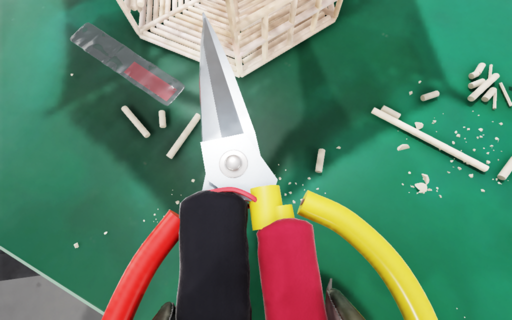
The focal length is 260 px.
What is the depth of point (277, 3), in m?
0.16
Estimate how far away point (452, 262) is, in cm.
15.7
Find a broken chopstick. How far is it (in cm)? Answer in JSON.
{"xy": [134, 120], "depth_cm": 18.7}
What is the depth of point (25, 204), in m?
0.18
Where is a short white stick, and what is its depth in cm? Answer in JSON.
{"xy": [176, 145], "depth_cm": 18.0}
